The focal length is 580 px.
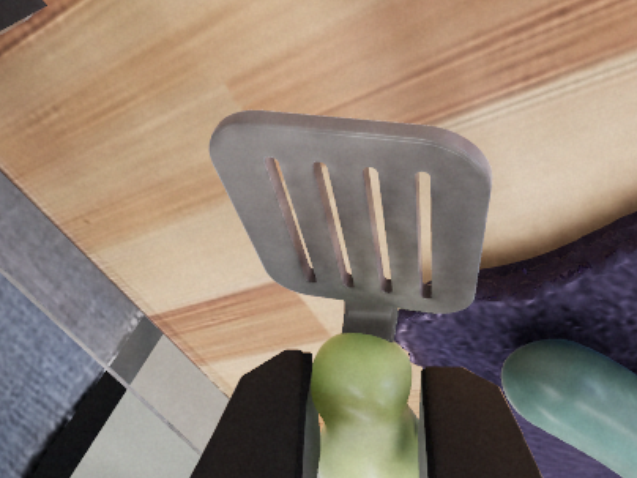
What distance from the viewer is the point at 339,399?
0.091m

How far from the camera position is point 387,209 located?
7.2 cm

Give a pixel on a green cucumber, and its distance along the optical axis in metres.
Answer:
(612,404), 0.130 metres

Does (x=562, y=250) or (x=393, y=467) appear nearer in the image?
(x=393, y=467)

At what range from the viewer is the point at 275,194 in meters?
0.076

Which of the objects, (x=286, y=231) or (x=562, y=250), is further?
(x=562, y=250)

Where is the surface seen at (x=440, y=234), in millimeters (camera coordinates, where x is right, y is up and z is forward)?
(16, 1, 73)

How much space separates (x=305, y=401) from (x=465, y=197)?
44 millimetres

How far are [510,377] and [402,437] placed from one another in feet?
0.144

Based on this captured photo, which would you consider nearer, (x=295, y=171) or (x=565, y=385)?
(x=295, y=171)

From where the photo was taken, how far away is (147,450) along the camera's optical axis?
1576mm

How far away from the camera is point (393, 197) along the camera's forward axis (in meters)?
0.070

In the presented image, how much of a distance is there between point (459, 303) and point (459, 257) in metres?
0.013

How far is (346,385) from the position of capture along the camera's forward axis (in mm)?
91

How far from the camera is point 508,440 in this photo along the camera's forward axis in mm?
82

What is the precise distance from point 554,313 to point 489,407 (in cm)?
6.1

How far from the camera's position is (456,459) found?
7.9cm

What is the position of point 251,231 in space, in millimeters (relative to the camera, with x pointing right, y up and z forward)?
(-9, 1, 85)
